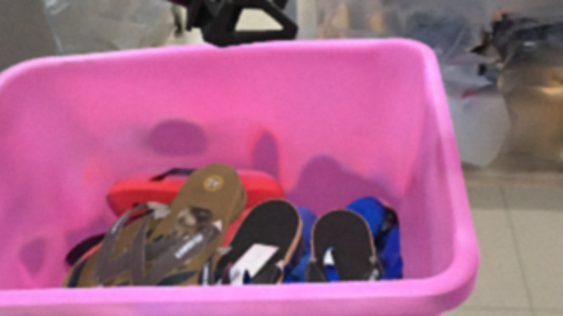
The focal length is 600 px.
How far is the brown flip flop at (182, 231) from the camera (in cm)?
74.4
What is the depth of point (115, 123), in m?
0.796
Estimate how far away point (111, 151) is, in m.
0.820
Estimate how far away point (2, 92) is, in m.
0.719
